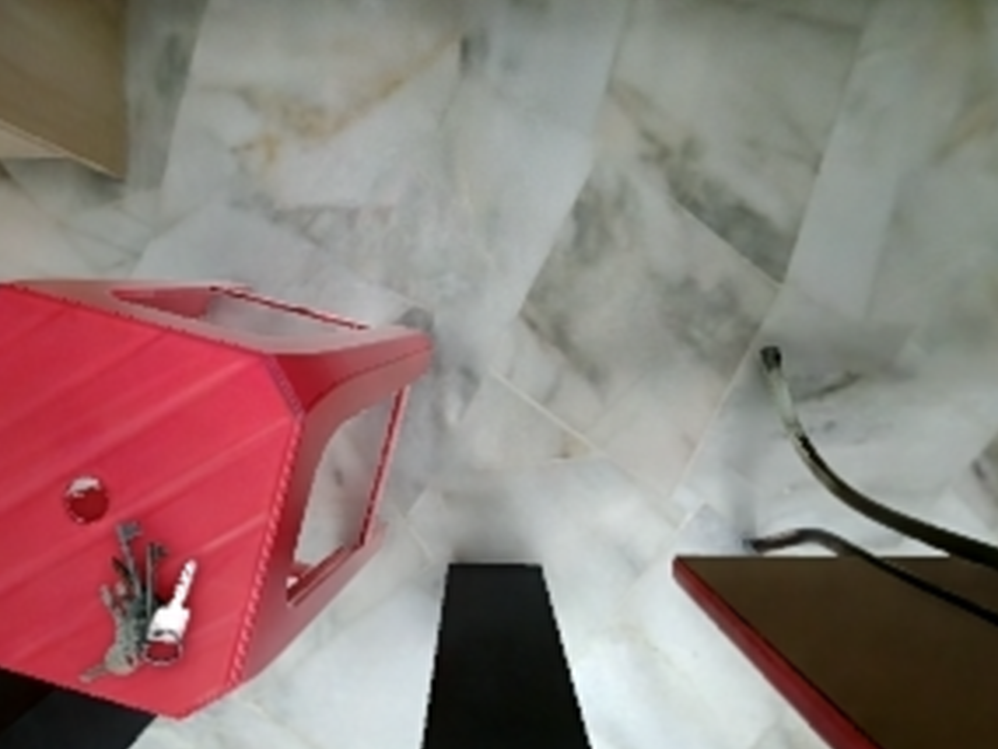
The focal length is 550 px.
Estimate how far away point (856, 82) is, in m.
0.783
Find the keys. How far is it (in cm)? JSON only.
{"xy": [148, 607], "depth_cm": 37.4}
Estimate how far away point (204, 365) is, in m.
0.385
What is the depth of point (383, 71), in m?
0.818
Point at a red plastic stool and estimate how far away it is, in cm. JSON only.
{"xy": [15, 397], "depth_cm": 39.3}
